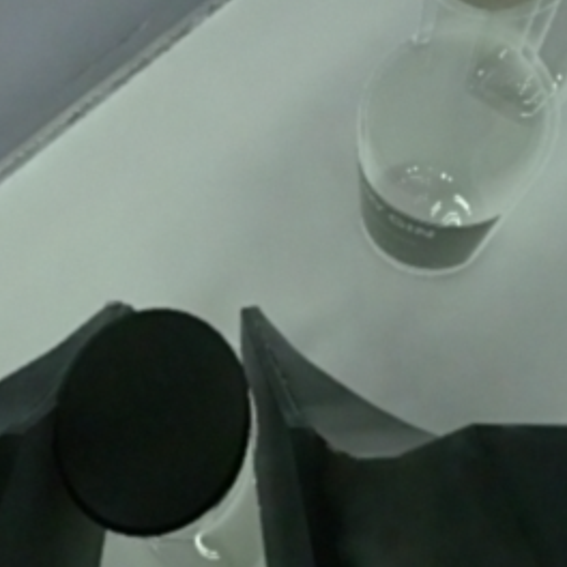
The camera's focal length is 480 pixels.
Q: Work out how far point x=413, y=342 is from the camera's viewpoint. Give it in inches.
A: 12.7 inches
Q: Tell me the distance between point x=211, y=488 and point x=172, y=301. Give it in inches.
A: 11.0 inches
Q: Depth-wise, which is further back, point x=211, y=488 or point x=482, y=471?
A: point x=211, y=488
Q: I want to know how far point x=430, y=303 is from the camera. Give it in inches.
A: 12.8 inches
Q: How far into the scene is point x=67, y=301, counting from the camera in inches?
A: 13.9 inches
Q: How much is the distance from point x=213, y=271 to point x=482, y=471 in inches?
A: 12.6 inches
Q: Depth reading at point x=172, y=301 in inches?
A: 13.5 inches
Q: what depth is point x=213, y=271 at
Give it in inches.
A: 13.5 inches
